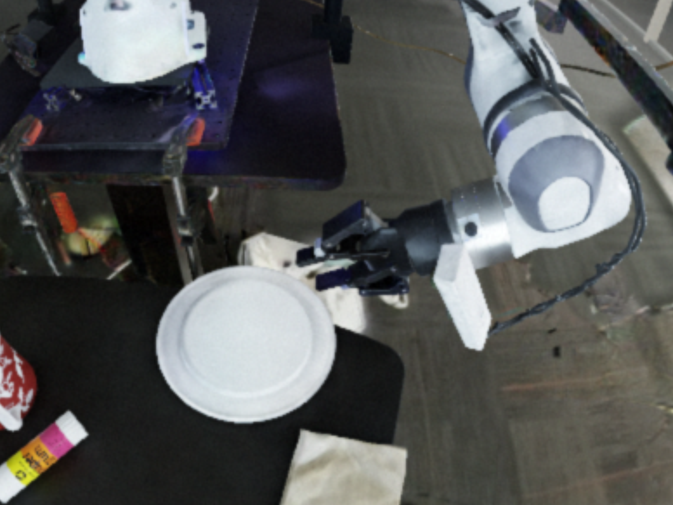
how wide would u say the white plate at x=215, y=337 is
Roughly is fine. 19 cm
At what distance from the camera does the white plate at x=215, y=337 appear? Roughly is fine. 48 cm
What depth does the camera see the glue stick at x=61, y=436 at? Roughly is fine. 38 cm
